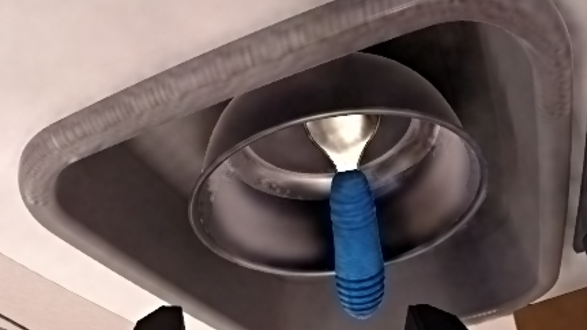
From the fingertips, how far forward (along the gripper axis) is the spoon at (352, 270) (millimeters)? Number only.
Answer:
86
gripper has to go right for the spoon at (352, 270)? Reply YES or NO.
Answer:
YES
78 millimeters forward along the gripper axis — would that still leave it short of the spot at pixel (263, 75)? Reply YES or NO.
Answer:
NO
